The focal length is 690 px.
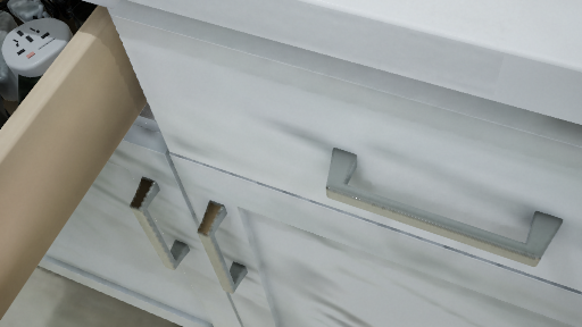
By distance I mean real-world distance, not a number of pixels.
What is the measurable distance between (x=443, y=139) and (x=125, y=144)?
1.007 ft

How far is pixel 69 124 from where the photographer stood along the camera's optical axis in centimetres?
48.4

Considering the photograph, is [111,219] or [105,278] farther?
[105,278]

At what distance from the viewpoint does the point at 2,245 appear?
45.7 cm

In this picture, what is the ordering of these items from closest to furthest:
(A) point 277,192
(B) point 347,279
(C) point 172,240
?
(A) point 277,192
(B) point 347,279
(C) point 172,240

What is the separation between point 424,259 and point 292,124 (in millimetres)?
168

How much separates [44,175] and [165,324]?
2.709 ft

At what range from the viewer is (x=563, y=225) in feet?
1.398

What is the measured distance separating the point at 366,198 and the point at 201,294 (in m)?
0.508

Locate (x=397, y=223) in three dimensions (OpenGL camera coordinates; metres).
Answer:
(0.079, -0.044, -0.514)

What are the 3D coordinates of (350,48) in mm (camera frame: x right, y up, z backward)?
(30, 58, -349)

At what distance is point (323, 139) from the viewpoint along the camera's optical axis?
0.461 m

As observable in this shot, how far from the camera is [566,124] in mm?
369

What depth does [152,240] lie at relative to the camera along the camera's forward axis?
0.692 m

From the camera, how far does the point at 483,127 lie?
0.381 metres

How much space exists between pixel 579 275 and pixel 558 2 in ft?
0.730

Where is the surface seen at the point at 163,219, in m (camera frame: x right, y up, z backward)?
(-0.133, -0.059, -0.724)

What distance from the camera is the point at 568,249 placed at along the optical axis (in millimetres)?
445

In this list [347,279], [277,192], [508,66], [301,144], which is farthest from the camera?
[347,279]

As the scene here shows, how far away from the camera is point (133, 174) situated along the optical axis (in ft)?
2.144

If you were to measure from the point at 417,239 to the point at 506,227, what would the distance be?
0.083 meters

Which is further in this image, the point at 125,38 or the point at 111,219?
the point at 111,219

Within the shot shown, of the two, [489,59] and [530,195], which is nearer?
[489,59]
